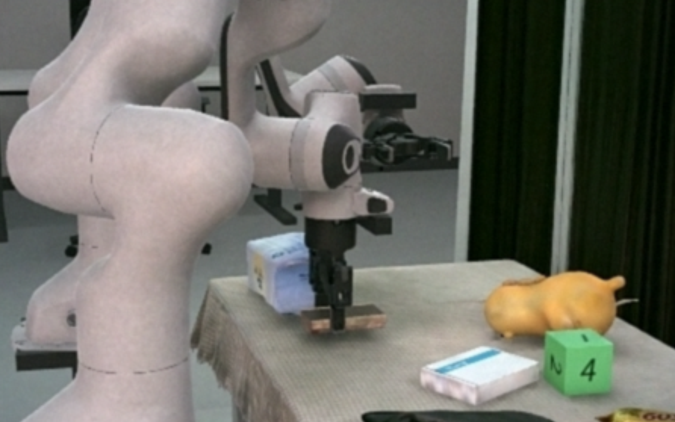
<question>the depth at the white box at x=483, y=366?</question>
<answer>146 cm.</answer>
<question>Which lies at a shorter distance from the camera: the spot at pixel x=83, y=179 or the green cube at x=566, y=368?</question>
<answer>The spot at pixel x=83, y=179.</answer>
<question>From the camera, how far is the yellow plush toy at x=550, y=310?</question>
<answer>159 cm.</answer>
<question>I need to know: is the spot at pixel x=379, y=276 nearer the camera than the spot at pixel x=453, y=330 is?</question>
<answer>No.</answer>
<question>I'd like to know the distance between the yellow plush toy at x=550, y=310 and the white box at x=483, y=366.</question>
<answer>19 cm.</answer>
